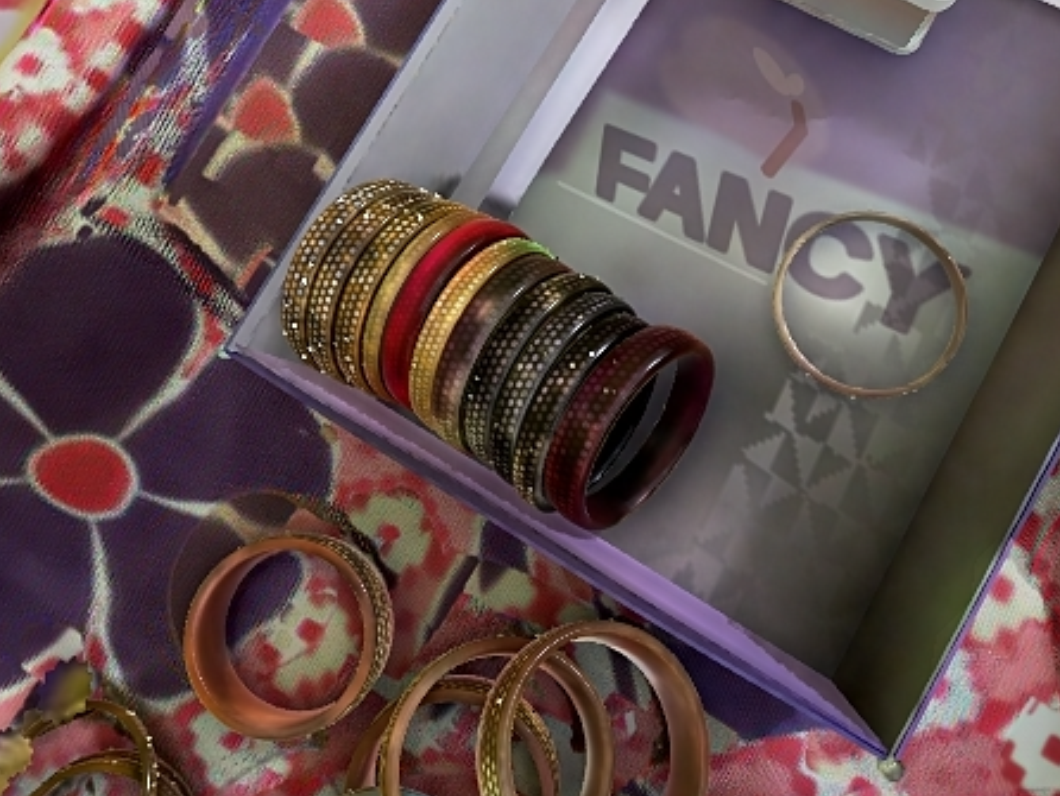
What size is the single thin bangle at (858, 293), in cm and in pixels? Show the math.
Actual span ≈ 6.6 cm
Edge pixels: (801, 236), (938, 373)
Span in the image = sqrt((938 - 801)^2 + (373 - 236)^2) = 194 px
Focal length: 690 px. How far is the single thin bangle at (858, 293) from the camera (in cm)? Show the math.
Depth = focal length * actual span / span in the image = 690 * 6.6 / 194 = 23.5 cm
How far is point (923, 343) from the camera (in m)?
0.24
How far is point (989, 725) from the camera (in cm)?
22.7
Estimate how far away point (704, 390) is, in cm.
22.3
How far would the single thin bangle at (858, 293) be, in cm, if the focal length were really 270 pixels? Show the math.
Depth = focal length * actual span / span in the image = 270 * 6.6 / 194 = 9.2 cm
